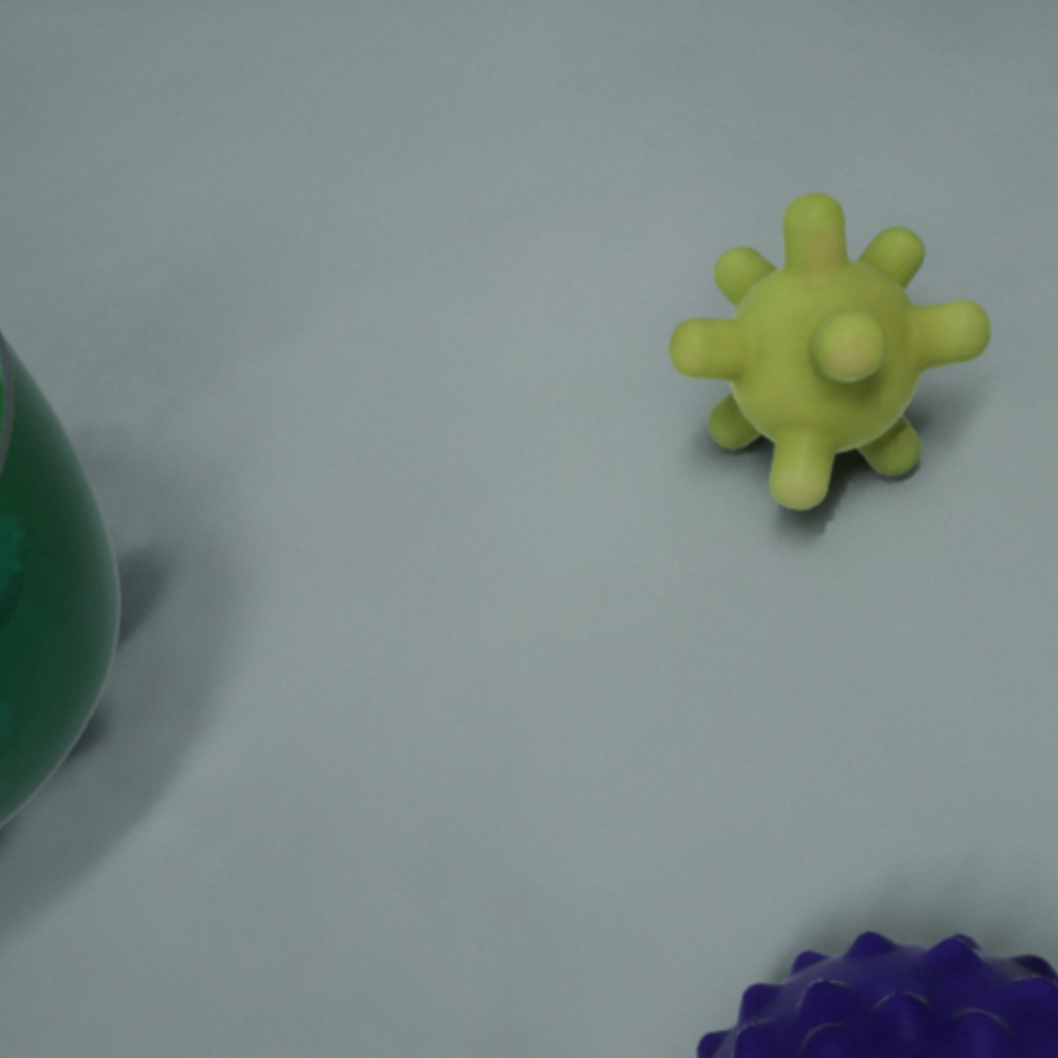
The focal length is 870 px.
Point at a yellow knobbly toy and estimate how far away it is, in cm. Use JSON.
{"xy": [840, 371], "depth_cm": 18.5}
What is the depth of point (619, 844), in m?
0.194
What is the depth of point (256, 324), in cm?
29.8
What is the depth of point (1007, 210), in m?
0.290
